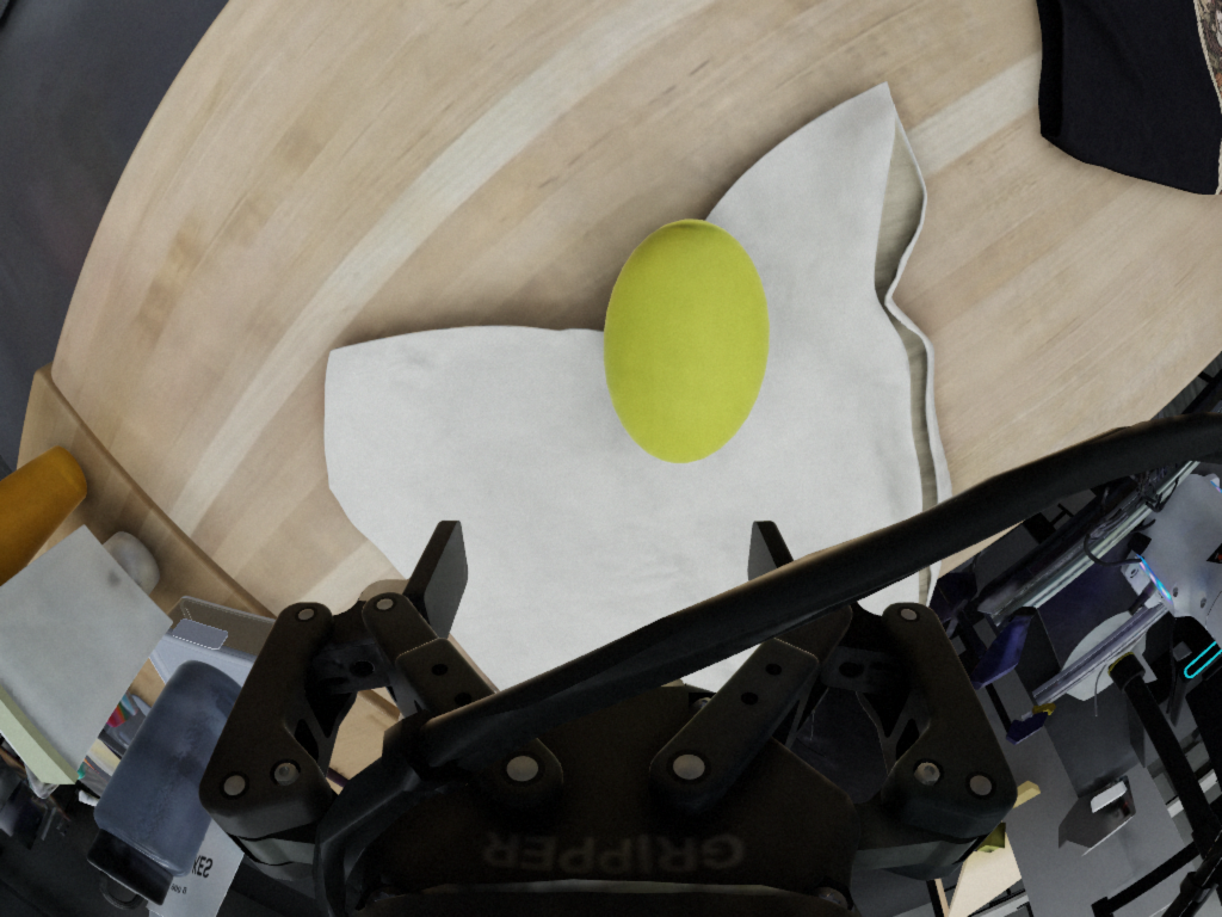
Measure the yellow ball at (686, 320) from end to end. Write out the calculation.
Real span ≈ 10.1 cm
Edges: (686, 219), (686, 462)
Apparent span = 462 − 219 = 243 px
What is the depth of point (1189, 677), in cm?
44.6
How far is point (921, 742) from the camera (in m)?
0.078
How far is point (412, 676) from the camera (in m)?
0.092
